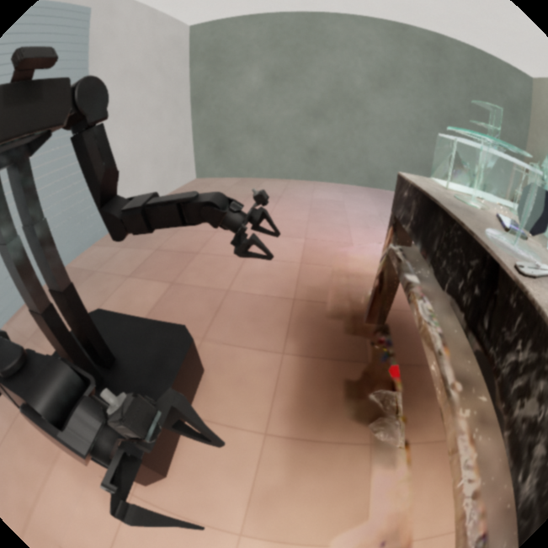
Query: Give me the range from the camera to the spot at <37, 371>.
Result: 5.7 in
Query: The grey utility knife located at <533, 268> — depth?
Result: 10.5 in
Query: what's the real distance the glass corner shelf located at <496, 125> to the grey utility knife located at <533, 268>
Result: 29.5 in
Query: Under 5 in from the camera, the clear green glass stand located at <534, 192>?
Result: No
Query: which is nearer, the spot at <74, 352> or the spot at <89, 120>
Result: The spot at <89, 120>
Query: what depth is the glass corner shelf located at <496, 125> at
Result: 22.2 in
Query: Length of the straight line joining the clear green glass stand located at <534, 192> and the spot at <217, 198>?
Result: 27.0 in
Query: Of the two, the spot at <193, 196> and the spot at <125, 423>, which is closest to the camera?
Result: The spot at <125, 423>
